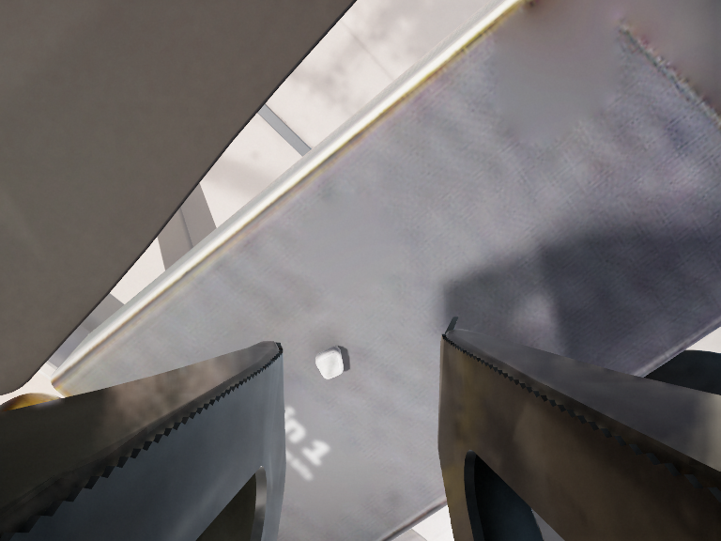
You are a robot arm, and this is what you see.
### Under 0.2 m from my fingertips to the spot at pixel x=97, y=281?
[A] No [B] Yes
B

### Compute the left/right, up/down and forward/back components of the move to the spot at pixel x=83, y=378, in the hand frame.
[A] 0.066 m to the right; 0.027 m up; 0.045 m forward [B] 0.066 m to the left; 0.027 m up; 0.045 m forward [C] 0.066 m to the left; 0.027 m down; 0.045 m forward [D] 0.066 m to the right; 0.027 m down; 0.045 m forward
C

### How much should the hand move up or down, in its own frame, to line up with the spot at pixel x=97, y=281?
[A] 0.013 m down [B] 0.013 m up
A

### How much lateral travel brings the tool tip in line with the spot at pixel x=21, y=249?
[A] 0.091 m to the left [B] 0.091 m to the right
A

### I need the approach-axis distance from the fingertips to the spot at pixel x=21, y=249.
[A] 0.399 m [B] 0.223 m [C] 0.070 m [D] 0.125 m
C

